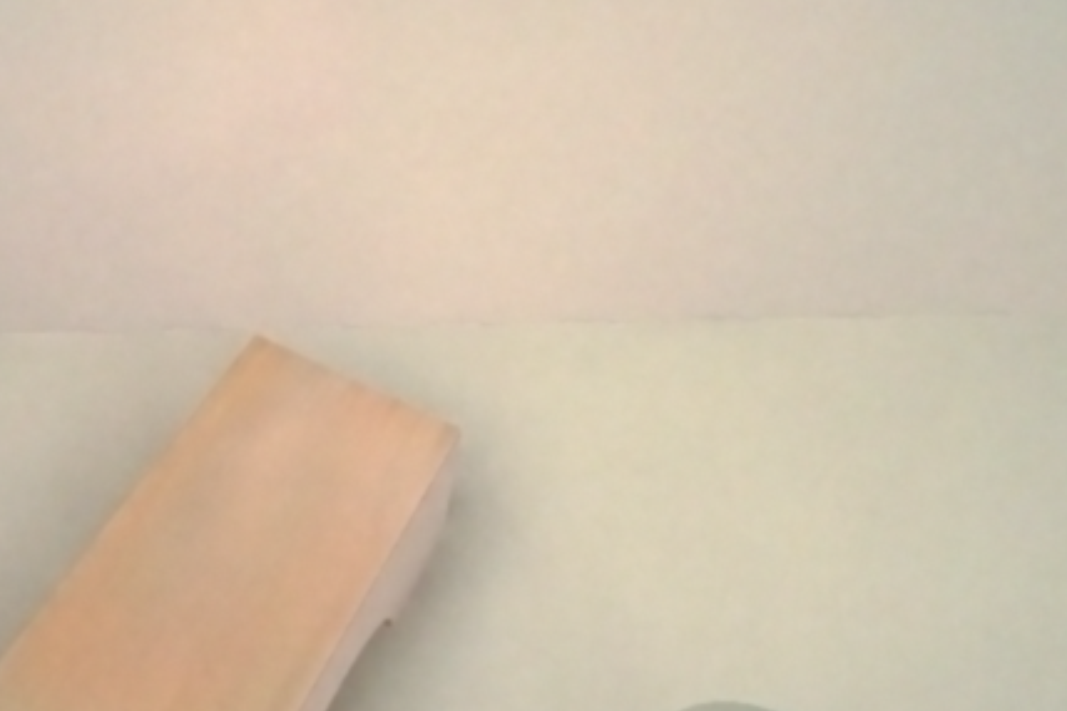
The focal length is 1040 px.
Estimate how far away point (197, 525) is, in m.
0.113
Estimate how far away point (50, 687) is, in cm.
10.2
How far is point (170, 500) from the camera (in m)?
0.115
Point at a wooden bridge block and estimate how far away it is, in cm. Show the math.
Location: (289, 543)
Edge pixels: (80, 559), (332, 698)
Span in pixels = √((332 - 80)² + (698 - 559)²) = 288 px
Real span ≈ 3.1 cm
Depth = focal length × real span / span in pixels = 1040 × 3.1 / 288 = 11.2 cm
